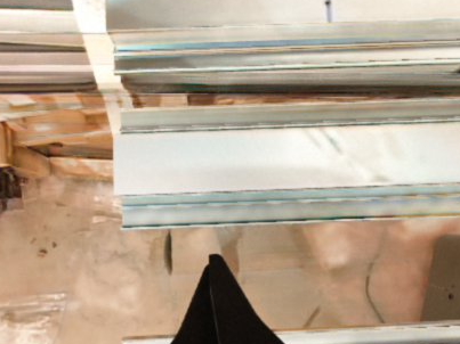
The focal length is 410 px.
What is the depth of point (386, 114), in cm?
29.8
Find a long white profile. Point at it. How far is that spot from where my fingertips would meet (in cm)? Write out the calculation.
Where the fingertips would meet: pixel (214, 275), depth ~ 11.2 cm
Long white profile: pixel (185, 179), depth ~ 26.5 cm
Forward = object depth - fingertip depth = 26.5 - 11.2 = 15.3 cm
Right of the fingertips ~ -1.7 cm
Down from the fingertips ~ -2.2 cm
Total distance = sqrt(forward**2 + right**2 + down**2) = sqrt(15.3**2 + (-1.7)**2 + (-2.2)**2) = 15.6 cm
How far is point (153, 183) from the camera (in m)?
0.264
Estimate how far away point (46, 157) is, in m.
1.146
